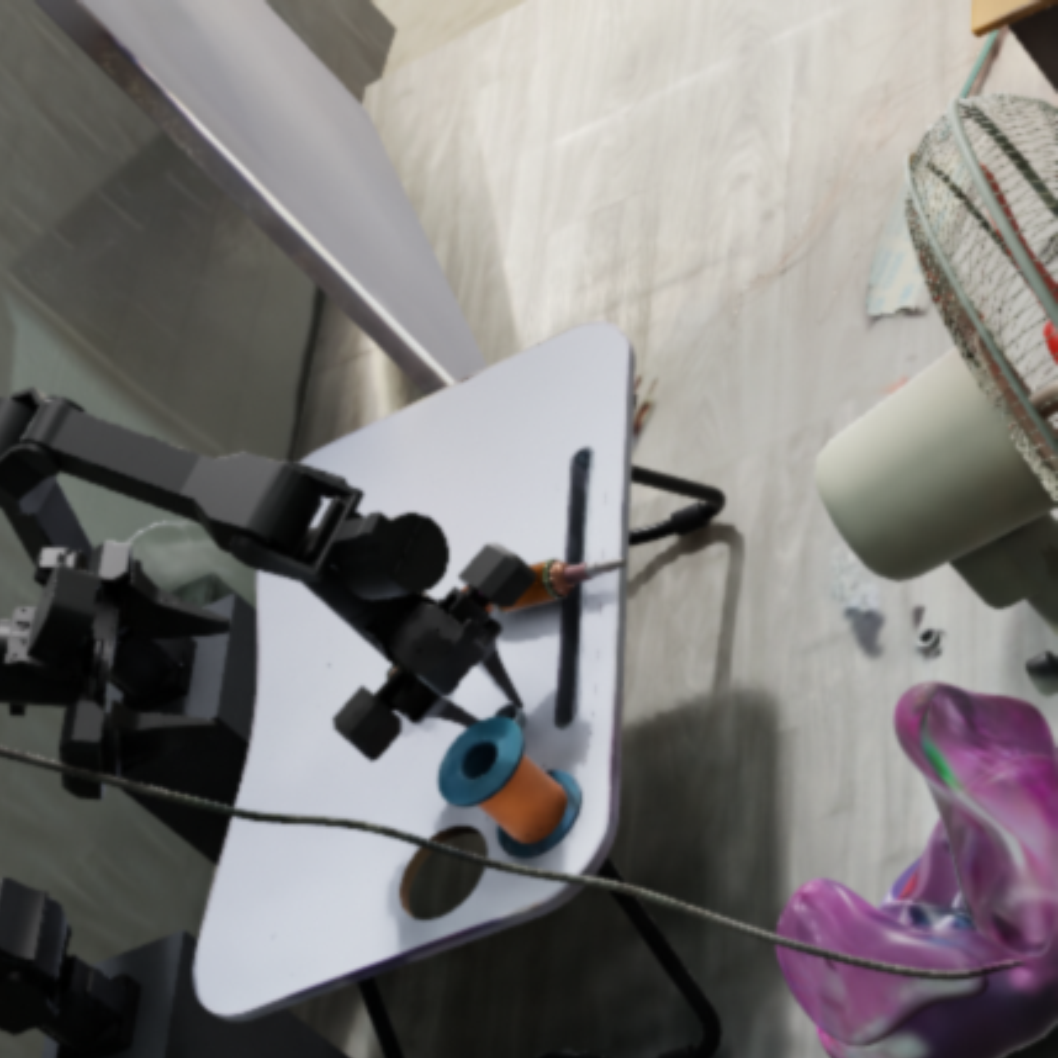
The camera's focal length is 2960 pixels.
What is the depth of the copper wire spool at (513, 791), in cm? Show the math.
Physical span ≈ 10.5 cm
Opposite edges: (456, 739), (564, 838)
Span in pixels = √((564 - 456)² + (838 - 739)²) = 147 px
Depth = focal length × physical span / span in pixels = 2960 × 10.5 / 147 = 211.4 cm
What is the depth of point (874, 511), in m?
1.685
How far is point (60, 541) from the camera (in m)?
2.388
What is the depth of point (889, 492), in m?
1.680
